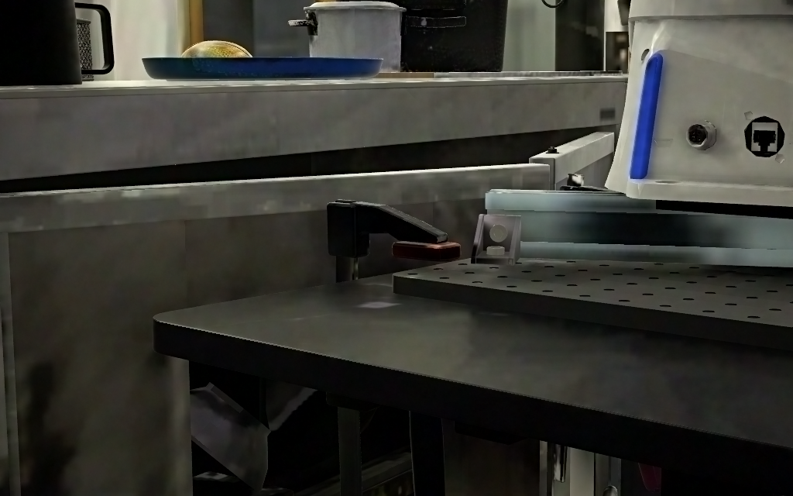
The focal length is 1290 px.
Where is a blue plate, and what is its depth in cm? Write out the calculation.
Pixel: (215, 64)
Endpoints: (145, 68), (380, 68)
Span in the image = 380 − 145 = 235 px
Actual span ≈ 23.4 cm
Depth = focal length × actual span / span in the image = 1290 × 23.4 / 235 = 128.5 cm
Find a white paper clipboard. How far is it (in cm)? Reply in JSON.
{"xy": [527, 74], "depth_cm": 146.7}
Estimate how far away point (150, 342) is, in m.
0.85
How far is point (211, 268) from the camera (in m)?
0.87
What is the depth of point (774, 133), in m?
0.75
